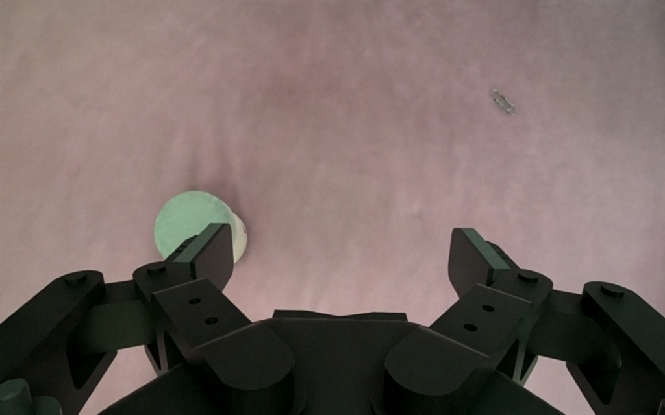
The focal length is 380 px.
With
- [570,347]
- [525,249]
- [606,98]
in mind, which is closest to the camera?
[570,347]

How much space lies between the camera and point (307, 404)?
6.2 centimetres

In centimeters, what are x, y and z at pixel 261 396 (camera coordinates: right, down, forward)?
(-1.0, 2.7, 5.5)

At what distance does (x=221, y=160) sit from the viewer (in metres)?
0.33

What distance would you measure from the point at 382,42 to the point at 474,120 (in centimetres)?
10.7

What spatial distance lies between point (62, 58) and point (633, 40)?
20.11 inches

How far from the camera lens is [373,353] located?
0.07 meters

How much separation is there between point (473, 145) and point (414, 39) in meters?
0.11

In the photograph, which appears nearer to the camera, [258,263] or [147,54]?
[258,263]

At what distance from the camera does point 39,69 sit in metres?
0.36

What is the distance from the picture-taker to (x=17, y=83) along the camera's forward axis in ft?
1.18

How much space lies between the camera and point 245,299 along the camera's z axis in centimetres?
29.6

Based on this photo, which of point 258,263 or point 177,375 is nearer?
point 177,375

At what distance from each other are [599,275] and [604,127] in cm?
11.9

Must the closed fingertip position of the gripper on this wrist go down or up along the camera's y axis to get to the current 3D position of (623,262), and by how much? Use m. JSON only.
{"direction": "down", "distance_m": 0.027}

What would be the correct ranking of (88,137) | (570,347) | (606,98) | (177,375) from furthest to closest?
(88,137) > (606,98) > (570,347) > (177,375)

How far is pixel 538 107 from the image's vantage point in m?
0.31

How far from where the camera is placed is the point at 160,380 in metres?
0.07

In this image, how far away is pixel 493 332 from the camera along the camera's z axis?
7.2 centimetres

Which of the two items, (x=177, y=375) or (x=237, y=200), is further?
(x=237, y=200)

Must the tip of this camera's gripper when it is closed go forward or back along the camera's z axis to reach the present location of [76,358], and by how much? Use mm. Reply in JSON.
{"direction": "back", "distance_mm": 56}

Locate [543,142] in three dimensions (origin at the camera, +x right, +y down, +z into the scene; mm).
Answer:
(169, -52, 306)

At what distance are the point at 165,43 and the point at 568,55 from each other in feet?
1.17

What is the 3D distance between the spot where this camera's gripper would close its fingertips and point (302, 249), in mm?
150

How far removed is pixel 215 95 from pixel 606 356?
32.9 cm

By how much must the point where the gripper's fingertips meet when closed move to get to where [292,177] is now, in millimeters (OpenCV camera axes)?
(-36, -39, 161)

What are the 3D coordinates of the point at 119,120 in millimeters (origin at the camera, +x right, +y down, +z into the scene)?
(-191, -78, 342)
